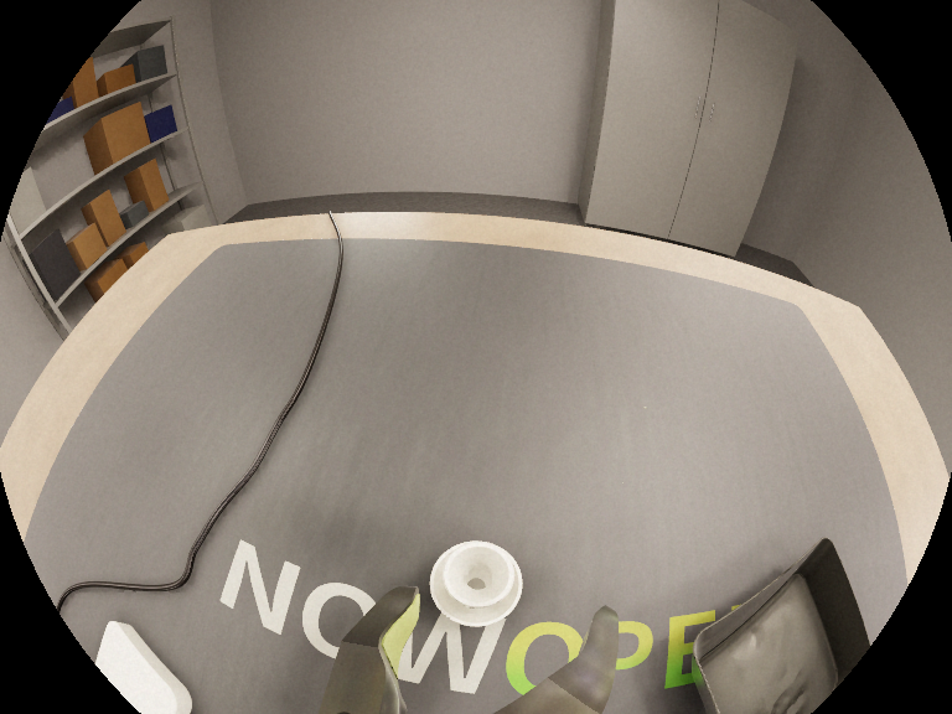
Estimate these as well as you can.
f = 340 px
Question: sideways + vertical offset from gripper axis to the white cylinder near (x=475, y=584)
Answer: 2 mm to the right, 43 mm down

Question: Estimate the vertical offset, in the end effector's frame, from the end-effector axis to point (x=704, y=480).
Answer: 25 mm down

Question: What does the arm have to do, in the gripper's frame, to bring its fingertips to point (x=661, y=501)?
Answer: 104 mm to the right, 29 mm down, 70 mm forward

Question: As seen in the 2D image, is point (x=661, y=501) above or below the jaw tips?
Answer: above

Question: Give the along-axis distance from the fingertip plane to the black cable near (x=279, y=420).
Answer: 106 mm

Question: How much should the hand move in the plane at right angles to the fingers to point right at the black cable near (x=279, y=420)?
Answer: 120 mm to the left, 3 mm up

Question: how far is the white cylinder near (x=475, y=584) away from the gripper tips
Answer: 57 mm

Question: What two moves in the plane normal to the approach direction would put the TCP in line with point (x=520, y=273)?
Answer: 42 mm to the right, 89 mm up

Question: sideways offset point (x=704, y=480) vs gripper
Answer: 139 mm to the right

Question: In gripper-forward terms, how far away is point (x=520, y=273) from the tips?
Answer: 244 mm

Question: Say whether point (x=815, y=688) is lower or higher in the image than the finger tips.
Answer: lower

